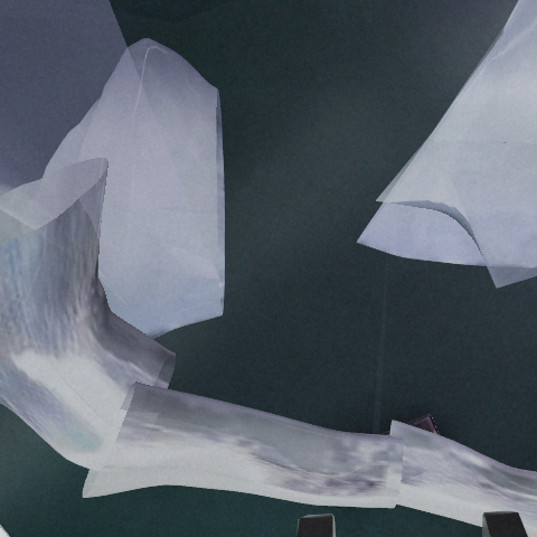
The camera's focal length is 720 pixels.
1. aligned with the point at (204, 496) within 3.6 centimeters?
No.
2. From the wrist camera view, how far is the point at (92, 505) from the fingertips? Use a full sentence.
The point at (92, 505) is located 12.1 centimeters from the end effector's fingertips.
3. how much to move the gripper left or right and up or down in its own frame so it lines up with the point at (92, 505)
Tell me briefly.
You'd move 10.0 centimeters left and 3.3 centimeters down.
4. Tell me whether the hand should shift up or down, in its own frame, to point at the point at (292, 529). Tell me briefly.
Move down.
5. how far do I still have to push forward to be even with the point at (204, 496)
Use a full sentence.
The forward offset of the point at (204, 496) from the gripper's fingertips along the tool axis is 6.0 centimeters.
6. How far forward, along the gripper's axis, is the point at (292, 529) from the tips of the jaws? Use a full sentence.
The forward offset of the point at (292, 529) from the gripper's fingertips along the tool axis is 5.6 centimeters.
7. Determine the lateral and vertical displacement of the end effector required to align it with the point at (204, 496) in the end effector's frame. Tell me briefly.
The gripper should go 6.2 centimeters left and 3.0 centimeters down.
